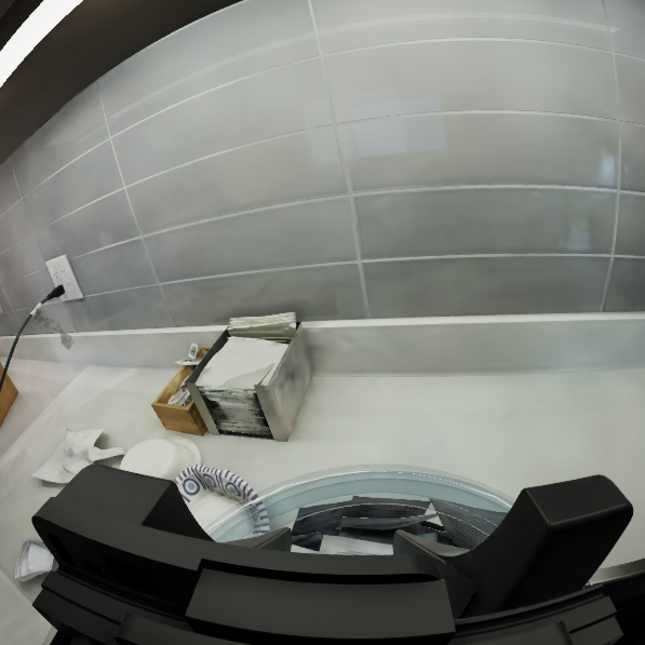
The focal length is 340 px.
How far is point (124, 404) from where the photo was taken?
636 mm

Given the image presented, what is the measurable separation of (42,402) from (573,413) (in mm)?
1167

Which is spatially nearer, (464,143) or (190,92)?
(464,143)

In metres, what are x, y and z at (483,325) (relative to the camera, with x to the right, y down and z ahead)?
(0.246, 0.004, 0.488)

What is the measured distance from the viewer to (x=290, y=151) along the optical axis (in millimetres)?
444

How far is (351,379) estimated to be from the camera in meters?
0.586

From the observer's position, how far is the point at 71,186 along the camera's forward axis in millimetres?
557

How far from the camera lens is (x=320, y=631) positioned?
2.5 centimetres

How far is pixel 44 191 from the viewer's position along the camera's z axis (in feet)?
1.906

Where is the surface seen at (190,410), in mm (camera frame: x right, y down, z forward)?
(-206, 135, 499)

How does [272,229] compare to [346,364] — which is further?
[346,364]

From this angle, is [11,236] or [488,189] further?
[11,236]

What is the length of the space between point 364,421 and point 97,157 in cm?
67.8

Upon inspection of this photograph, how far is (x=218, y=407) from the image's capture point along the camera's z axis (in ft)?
1.624

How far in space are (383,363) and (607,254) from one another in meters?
0.412

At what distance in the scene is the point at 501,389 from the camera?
48.6 cm

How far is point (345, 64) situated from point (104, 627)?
1.658 feet

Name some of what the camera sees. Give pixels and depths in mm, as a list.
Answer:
- crumpled white paper [67,465]: 459 mm
- folded napkins [276,326]: 556 mm
- metal napkin holder [296,364]: 536 mm
